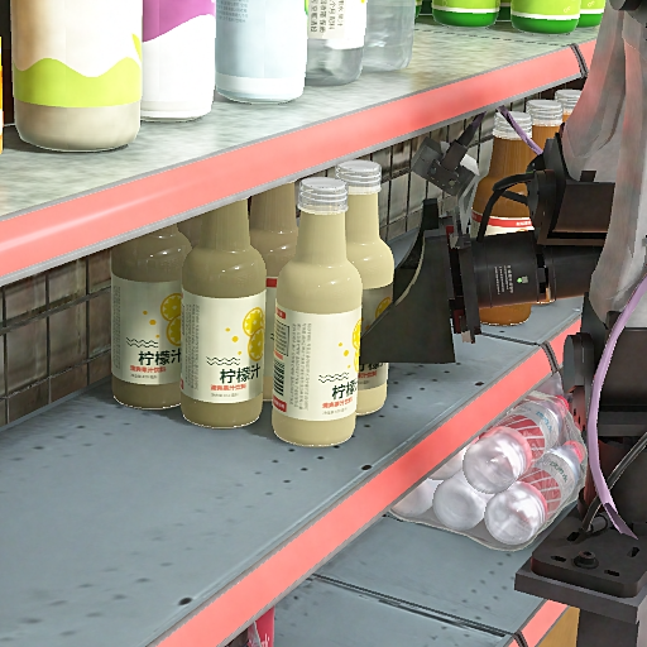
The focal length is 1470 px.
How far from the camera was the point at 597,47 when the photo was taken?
1.02 meters

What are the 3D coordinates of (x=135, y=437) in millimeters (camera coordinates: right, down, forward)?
(-143, 87, 1123)

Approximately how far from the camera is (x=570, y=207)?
1.07m

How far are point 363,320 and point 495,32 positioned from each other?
1.171ft

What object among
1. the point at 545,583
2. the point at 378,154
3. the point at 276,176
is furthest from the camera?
the point at 378,154

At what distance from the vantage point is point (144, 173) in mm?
743

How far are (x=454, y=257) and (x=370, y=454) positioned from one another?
0.542 feet

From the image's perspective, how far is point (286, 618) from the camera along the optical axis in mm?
1476

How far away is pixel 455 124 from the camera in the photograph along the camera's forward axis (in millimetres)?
2004

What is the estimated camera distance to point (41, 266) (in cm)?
66.2

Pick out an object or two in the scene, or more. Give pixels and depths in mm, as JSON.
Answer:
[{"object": "lemon juice bottle", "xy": [306, 319], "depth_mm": 1080}]

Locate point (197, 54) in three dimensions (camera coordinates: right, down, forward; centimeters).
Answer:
(-7.4, -15.8, 86.7)

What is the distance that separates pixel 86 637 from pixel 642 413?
390 mm

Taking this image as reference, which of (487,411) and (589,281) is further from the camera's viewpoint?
(487,411)

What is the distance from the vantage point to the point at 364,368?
3.817ft

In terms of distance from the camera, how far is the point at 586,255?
3.704 ft

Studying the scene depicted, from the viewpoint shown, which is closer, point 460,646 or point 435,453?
point 435,453

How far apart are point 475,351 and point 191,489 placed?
15.42 inches
